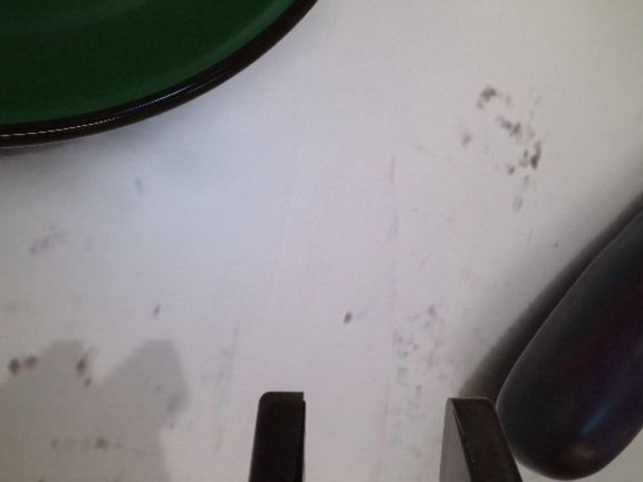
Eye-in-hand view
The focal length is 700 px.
(1) Depth-wise, point x=459, y=239 or point x=257, y=450: which comes first?
A) point x=459, y=239
B) point x=257, y=450
Solution: B)
(2) Distance between point x=642, y=146 and the purple eggplant @ x=610, y=367 please
A) 2.2 in
B) 4.0 in
C) 12.9 in
D) 7.2 in
Solution: B)
(3) Please compare point x=642, y=146 and the purple eggplant @ x=610, y=367 and say which is nearer to the camera.
A) the purple eggplant @ x=610, y=367
B) point x=642, y=146
Solution: A)
